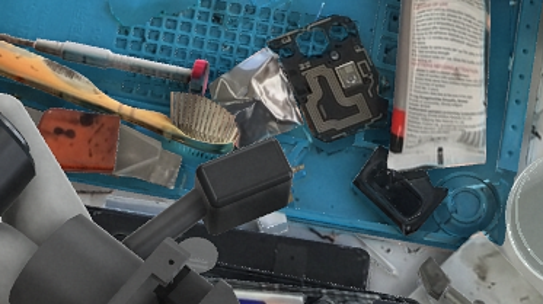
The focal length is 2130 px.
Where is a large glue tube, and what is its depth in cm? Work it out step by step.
Position in the image: (457, 28)
Opposite edges: (394, 84), (487, 87)
Span in the image = √((487 - 394)² + (87 - 84)²) = 93 px
Physical span ≈ 5.1 cm
Distance from the camera = focal length × physical span / span in the image = 2130 × 5.1 / 93 = 116.8 cm
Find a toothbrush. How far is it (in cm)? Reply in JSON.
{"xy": [32, 72], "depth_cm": 111.8}
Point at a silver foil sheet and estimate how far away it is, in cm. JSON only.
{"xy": [264, 90], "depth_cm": 114.0}
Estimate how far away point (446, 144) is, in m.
1.137
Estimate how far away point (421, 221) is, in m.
1.126
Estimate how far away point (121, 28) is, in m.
1.145
